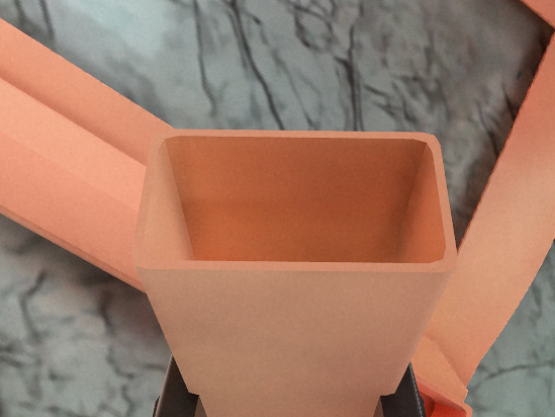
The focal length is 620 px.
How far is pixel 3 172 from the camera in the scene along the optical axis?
0.733 feet

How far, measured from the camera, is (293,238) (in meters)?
0.10

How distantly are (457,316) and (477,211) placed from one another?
5.2 cm

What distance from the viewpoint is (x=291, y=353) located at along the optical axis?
0.09 metres

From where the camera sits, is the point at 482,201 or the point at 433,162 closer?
the point at 433,162

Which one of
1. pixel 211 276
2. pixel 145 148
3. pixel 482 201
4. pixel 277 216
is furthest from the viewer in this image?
pixel 482 201

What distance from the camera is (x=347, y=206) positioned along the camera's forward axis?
0.298 feet

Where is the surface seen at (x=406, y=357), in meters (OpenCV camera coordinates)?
(0.019, 0.022, 0.090)

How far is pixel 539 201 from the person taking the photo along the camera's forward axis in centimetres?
31.5

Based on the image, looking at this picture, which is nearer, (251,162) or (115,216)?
(251,162)

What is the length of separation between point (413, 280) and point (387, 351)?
0.87 inches

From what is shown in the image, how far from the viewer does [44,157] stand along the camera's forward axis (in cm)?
22.9

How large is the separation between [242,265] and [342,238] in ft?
0.11

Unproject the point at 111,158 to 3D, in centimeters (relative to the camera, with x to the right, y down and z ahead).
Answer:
(-6.2, -1.9, 23.6)

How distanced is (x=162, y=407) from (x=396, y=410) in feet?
0.13

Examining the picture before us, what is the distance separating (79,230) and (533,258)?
0.22 m

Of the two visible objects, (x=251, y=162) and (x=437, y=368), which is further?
(x=437, y=368)

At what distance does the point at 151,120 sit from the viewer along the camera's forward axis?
25.5 centimetres

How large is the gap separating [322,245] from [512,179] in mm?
238

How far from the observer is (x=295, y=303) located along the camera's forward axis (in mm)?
75

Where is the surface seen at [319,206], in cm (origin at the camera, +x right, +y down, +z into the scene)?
(0.6, 0.0, 9.1)

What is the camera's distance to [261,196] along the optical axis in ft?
0.29

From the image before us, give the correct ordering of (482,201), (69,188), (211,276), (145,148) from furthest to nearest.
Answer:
(482,201), (145,148), (69,188), (211,276)
